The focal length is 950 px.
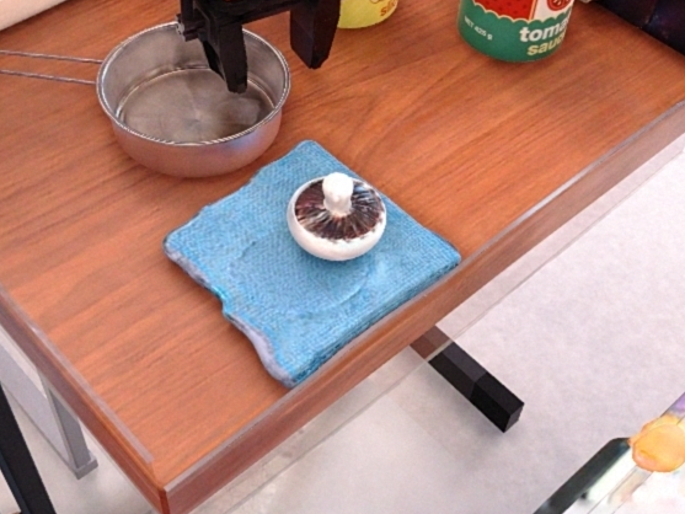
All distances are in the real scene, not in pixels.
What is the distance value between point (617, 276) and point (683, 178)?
0.252m

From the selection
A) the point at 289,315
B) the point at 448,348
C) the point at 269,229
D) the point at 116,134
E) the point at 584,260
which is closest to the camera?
the point at 289,315

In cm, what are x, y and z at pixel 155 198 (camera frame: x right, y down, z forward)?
(-9.3, -2.9, 47.3)

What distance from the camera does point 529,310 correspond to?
134.2 centimetres

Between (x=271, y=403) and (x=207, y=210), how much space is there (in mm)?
106

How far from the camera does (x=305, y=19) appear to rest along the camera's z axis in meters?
0.501

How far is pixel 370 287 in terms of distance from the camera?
0.432 metres

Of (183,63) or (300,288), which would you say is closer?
(300,288)

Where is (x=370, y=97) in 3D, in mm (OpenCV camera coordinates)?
(16, -88, 529)

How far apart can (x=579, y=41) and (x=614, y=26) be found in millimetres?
29

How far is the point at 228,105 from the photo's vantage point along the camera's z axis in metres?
0.517

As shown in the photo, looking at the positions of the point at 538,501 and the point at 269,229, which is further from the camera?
the point at 538,501

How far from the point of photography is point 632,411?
1.244m

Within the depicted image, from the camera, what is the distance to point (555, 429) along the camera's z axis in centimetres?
122.1

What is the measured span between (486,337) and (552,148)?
0.820m

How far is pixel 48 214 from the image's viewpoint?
0.463m

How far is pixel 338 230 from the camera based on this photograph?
419mm
